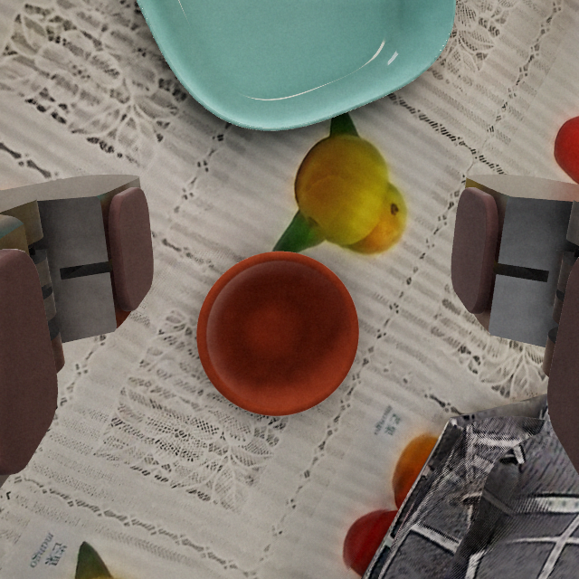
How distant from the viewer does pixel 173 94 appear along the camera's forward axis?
0.238m

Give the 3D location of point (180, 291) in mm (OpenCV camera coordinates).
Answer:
(-54, 1, 241)

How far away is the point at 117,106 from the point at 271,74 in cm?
7.7

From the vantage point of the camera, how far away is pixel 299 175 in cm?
25.2

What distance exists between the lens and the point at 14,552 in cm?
22.9

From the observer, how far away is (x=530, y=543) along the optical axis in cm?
23.5

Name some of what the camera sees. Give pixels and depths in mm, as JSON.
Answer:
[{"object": "small reddish-brown bowl", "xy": [253, 327], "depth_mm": 245}]

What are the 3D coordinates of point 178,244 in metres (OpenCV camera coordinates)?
(-0.054, -0.022, 0.240)

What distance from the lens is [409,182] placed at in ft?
0.866

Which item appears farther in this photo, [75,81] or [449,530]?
[449,530]

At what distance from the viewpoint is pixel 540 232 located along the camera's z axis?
104 mm

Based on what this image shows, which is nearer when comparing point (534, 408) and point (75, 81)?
point (75, 81)

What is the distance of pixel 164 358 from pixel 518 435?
19.6 cm

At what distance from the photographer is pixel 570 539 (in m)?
0.241

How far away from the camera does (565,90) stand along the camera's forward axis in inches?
11.11

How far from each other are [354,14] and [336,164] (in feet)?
0.252

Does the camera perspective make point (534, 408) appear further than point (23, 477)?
Yes
